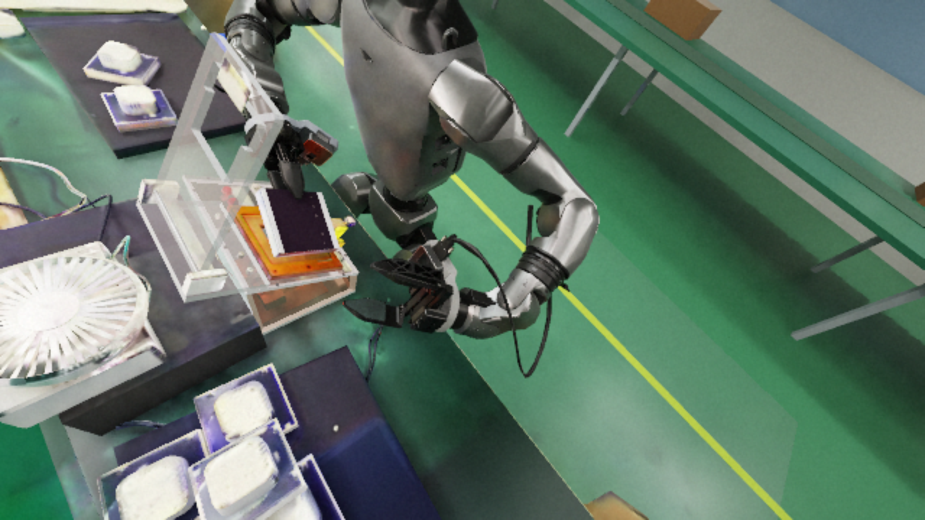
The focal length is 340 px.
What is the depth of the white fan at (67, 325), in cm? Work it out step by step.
True size ≈ 14.7 cm
Endpoints: (47, 255), (88, 398)
Size in the image = √((88 − 47)² + (398 − 255)²) = 149 px
Distance from the camera = focal length × true size ÷ size in the image = 340 × 14.7 ÷ 149 = 33.5 cm
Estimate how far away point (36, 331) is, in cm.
30.7
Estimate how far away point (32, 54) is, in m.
0.65
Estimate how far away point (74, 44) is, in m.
0.67
